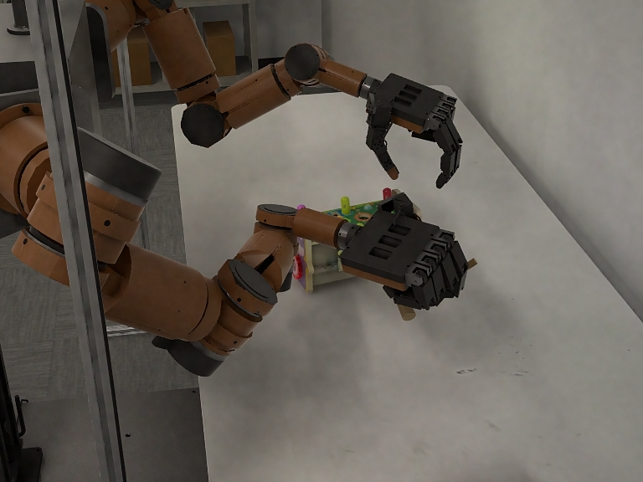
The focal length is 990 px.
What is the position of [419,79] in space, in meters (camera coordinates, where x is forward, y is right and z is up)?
(3.479, 0.343, 0.566)

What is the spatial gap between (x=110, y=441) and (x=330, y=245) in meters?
0.55

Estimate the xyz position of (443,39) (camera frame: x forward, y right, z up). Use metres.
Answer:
(3.146, 0.384, 0.636)

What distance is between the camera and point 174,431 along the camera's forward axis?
2.21 meters

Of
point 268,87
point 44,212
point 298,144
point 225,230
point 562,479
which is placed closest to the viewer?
point 44,212

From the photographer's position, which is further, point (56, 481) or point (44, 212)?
point (56, 481)

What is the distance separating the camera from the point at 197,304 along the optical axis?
1.37 m

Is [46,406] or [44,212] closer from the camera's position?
[44,212]

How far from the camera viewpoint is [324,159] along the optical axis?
8.212ft

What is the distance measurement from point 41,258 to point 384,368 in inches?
28.49

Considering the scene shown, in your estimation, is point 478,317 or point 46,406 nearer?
point 478,317

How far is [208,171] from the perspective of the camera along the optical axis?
8.027 ft

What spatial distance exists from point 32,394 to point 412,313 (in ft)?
5.59

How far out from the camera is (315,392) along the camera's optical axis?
1.67 meters

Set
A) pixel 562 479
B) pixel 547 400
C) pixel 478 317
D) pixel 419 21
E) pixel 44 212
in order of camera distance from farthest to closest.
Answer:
pixel 419 21 > pixel 478 317 > pixel 547 400 > pixel 562 479 > pixel 44 212

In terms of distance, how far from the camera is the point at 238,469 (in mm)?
1507

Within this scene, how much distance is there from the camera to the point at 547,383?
1.69 meters

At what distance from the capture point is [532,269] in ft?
6.61

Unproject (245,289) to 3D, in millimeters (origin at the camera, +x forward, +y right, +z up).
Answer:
(1467, -112, -72)

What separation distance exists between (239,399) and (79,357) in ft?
5.37

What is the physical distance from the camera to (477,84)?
284.4cm

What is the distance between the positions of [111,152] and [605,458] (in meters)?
0.88

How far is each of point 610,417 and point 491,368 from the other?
21.7cm
